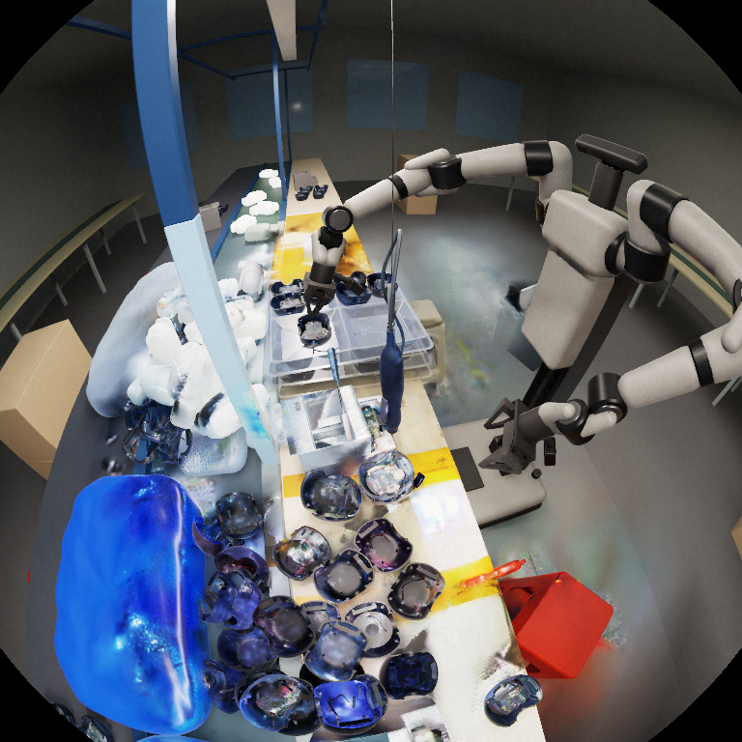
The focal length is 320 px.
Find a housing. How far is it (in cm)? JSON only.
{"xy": [303, 321], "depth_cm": 78.3}
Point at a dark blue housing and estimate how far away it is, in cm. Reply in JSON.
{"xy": [291, 696], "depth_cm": 26.1}
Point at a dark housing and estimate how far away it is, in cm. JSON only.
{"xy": [303, 555], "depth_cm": 50.4}
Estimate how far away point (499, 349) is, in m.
2.04
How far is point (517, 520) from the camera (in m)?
1.24
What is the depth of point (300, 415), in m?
0.56
